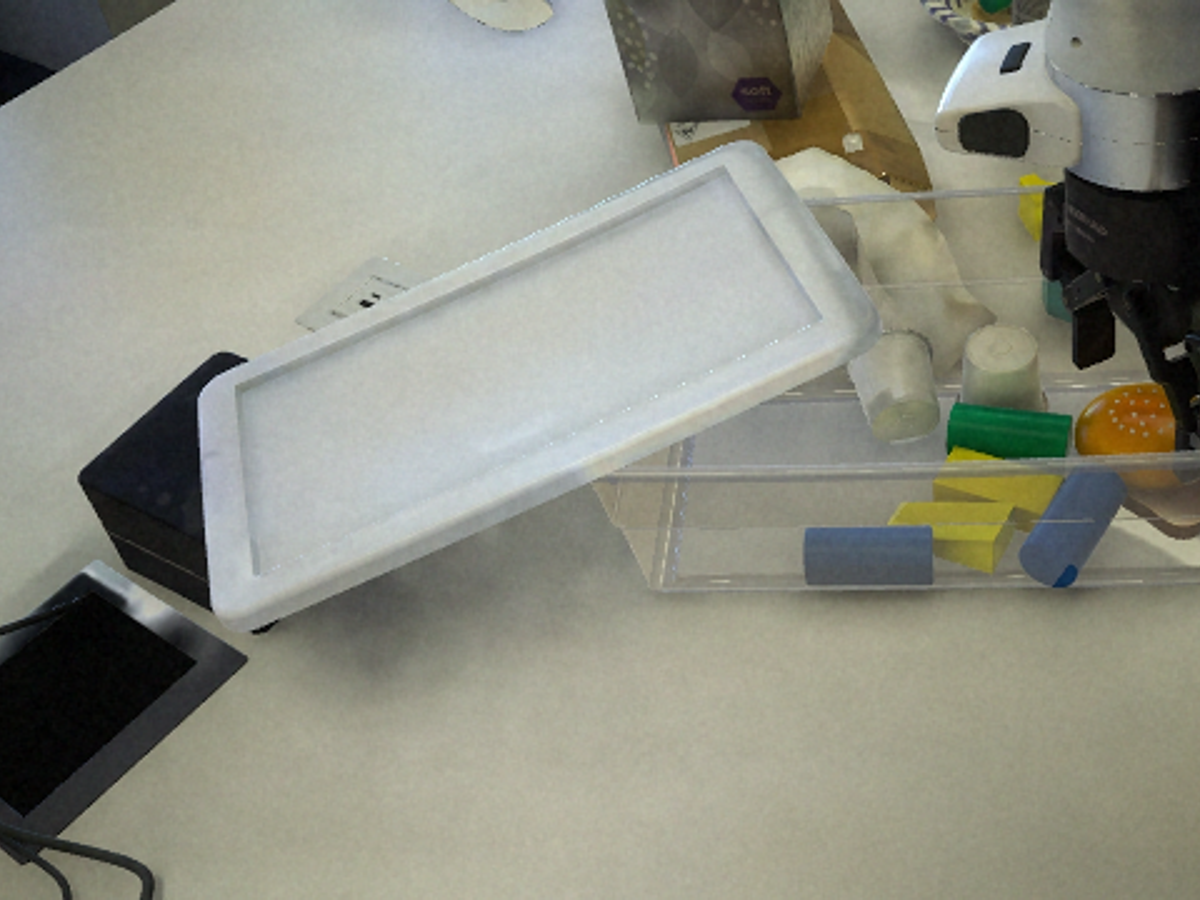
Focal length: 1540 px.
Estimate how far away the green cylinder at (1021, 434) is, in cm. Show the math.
Actual size ≈ 6.2 cm
Opposite edges: (947, 427), (1072, 439)
Apparent size = sqrt((1072 - 947)^2 + (439 - 427)^2) = 126 px
Depth = focal length * actual size / apparent size = 1540 * 6.2 / 126 = 75.8 cm
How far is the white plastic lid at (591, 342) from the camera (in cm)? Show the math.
Actual size ≈ 33.2 cm
Opposite edges: (205, 518), (827, 236)
Apparent size = sqrt((827 - 205)^2 + (518 - 236)^2) = 683 px
Depth = focal length * actual size / apparent size = 1540 * 33.2 / 683 = 74.9 cm
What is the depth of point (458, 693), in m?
0.769
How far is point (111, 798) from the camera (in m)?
0.760
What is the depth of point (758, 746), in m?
0.716
